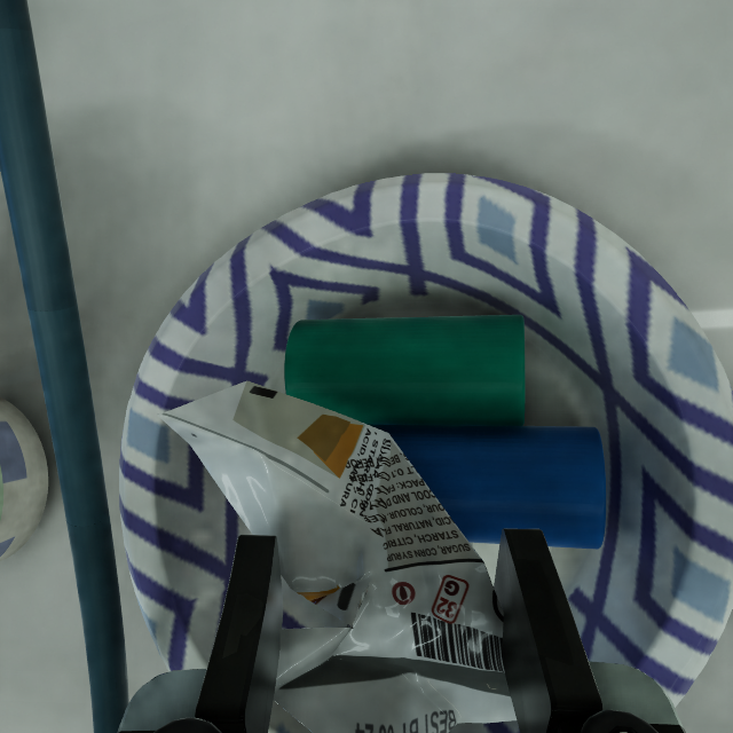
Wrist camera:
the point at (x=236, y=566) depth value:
11.6cm
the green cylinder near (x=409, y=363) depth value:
15.7cm
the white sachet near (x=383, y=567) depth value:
12.9cm
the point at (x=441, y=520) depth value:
12.8cm
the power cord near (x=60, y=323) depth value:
11.3cm
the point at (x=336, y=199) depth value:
15.7cm
